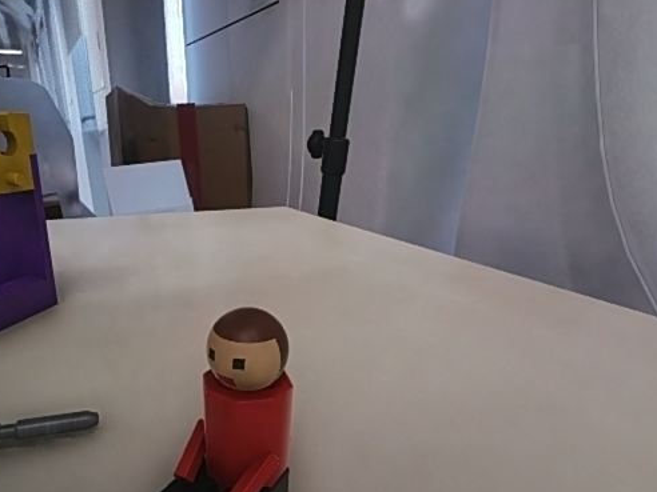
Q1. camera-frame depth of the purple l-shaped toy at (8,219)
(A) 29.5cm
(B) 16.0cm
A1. B

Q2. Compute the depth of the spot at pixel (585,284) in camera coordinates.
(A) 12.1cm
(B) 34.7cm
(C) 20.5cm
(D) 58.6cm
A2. B

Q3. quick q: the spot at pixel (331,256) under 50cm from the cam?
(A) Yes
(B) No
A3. A

